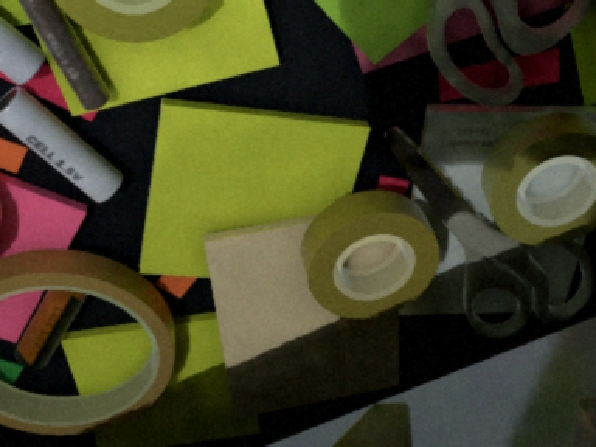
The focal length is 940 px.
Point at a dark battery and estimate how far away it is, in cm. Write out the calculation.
Location: (83, 81)
Opposite edges: (52, 58), (79, 41)
Apparent size = sqrt((79 - 52)^2 + (58 - 41)^2) = 32 px
Physical size: about 1.0 cm
Distance from the camera = focal length * physical size / apparent size = 940 * 1.0 / 32 = 29.4 cm
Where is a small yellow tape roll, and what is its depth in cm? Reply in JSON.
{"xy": [519, 145], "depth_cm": 34.8}
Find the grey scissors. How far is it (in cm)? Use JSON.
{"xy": [464, 221], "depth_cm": 37.1}
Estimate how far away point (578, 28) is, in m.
0.338
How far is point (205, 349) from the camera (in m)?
0.407
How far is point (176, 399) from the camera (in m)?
0.424
